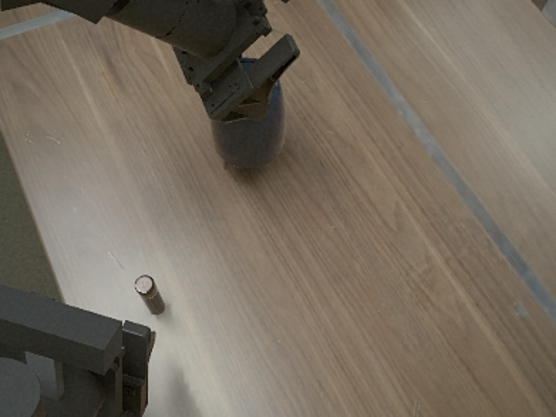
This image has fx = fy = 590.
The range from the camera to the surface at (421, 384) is 60.6 cm.
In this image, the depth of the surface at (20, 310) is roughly 37.6 cm.
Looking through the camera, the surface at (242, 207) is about 69.0 cm away.
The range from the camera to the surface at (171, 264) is 65.7 cm.
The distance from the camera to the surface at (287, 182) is 70.6 cm.
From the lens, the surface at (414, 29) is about 81.8 cm away.
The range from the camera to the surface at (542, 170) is 72.3 cm.
